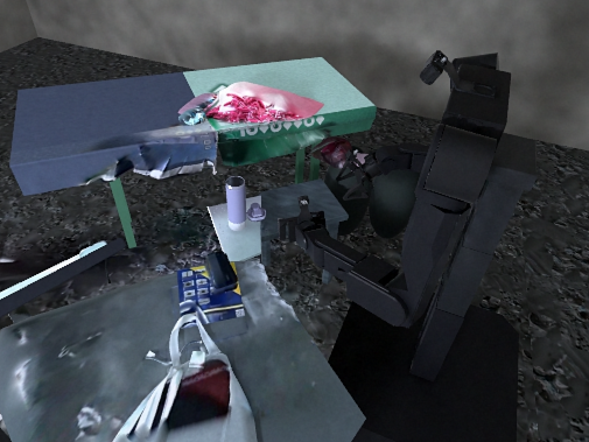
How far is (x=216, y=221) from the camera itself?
1686 mm

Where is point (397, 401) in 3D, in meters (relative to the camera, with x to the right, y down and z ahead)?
(0.321, 0.564, 1.369)

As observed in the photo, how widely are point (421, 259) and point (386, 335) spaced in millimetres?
758

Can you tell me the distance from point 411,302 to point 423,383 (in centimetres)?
62.0

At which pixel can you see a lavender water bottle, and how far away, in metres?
(239, 196), 1.536 metres

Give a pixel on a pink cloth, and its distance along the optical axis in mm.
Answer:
(208, 99), 1696 mm

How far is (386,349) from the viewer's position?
1.503 metres

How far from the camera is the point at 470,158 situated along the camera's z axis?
707 mm

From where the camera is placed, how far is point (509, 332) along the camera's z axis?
1565 mm

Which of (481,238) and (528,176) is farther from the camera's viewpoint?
(481,238)

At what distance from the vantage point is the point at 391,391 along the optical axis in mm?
1394

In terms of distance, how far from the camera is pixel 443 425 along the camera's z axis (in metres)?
1.320

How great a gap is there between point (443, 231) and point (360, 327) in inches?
33.08

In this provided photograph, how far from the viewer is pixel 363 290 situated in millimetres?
1005

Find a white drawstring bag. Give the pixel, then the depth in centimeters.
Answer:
(201, 440), 94.8 centimeters

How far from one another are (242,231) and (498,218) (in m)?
0.953

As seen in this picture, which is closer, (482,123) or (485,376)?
(482,123)

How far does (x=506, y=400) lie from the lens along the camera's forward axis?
137.9 cm

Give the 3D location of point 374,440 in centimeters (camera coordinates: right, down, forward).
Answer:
(24.2, 65.7, 132.3)

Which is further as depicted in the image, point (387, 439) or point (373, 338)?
point (373, 338)
